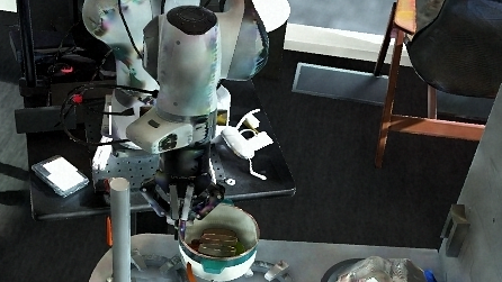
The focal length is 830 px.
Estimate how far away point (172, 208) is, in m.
1.243
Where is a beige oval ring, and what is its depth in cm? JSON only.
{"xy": [227, 240], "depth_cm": 127.8}
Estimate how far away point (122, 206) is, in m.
0.999
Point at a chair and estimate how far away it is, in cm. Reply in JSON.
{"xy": [475, 27], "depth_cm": 283.7}
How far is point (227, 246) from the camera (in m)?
1.272
